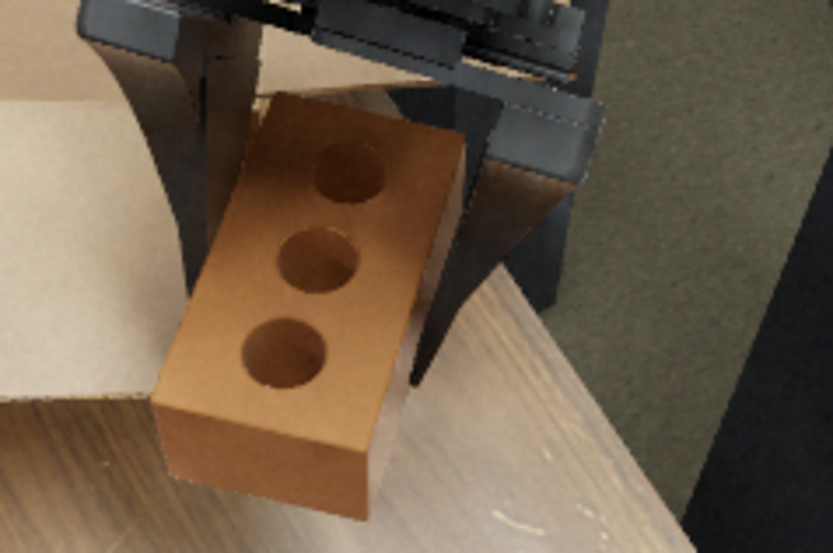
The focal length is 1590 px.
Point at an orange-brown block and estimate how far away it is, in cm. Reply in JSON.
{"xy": [285, 400], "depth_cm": 37.9}
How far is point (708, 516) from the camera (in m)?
1.206
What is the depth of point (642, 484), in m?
0.610
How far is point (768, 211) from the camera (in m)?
1.782
